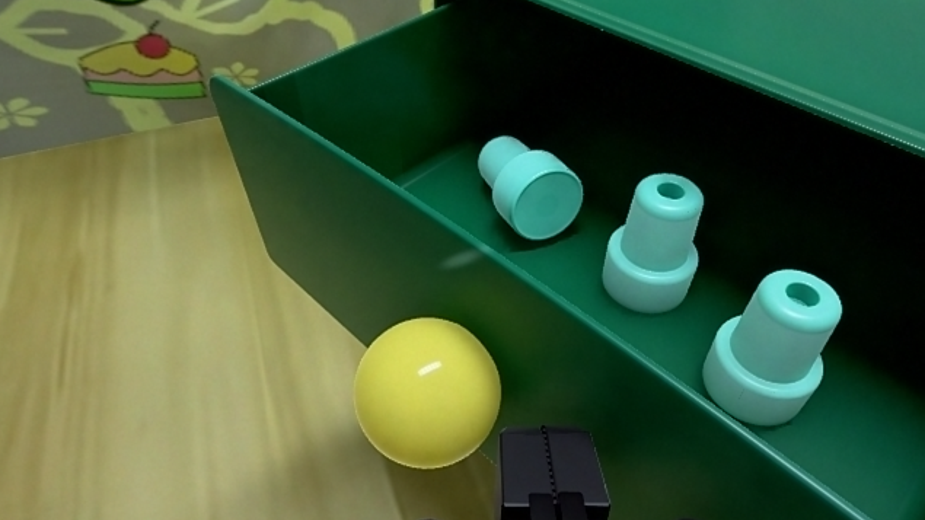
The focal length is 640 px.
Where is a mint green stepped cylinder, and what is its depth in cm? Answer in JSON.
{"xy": [544, 184], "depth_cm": 20.0}
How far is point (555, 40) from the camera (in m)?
0.264
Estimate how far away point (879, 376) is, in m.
0.178
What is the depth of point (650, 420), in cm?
10.4
